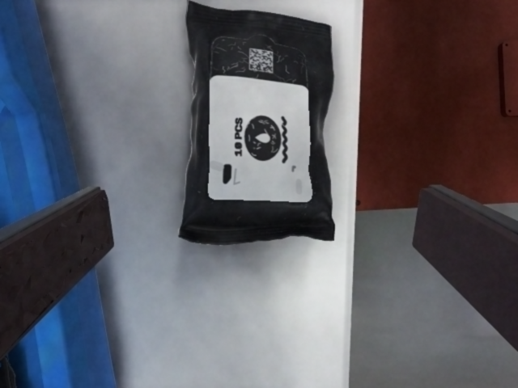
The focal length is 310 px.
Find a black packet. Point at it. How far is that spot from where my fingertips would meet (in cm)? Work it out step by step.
Where the fingertips would meet: at (263, 217), depth ≈ 9.7 cm
Black packet: at (254, 199), depth ≈ 16.0 cm
Ahead = object depth − fingertip depth = 16.0 − 9.7 = 6.3 cm
Right of the fingertips ≈ -0.4 cm
Down from the fingertips ≈ -0.5 cm
Distance = √(ahead² + right² + down²) = √(6.3² + (-0.4)² + (-0.5)²) = 6.3 cm
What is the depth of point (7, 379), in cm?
18.3
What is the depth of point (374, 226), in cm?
96.9
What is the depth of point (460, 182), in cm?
71.1
